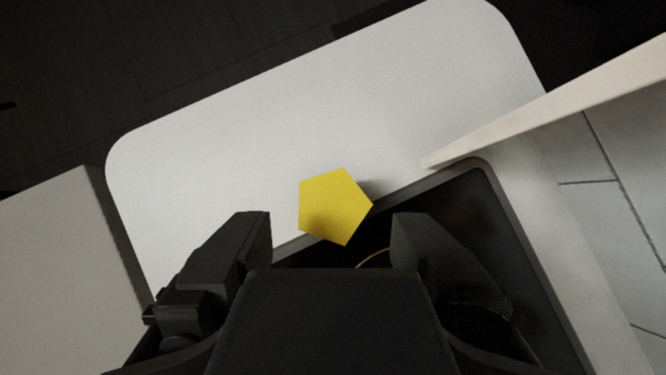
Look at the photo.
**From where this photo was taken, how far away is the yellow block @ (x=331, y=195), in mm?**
137

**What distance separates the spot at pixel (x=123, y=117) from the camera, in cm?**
74.7

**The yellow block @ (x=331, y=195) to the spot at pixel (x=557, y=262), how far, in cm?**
15.9

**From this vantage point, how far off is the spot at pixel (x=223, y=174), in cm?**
17.9

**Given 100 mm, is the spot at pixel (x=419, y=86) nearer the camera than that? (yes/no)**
no

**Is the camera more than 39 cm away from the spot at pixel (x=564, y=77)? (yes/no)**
yes

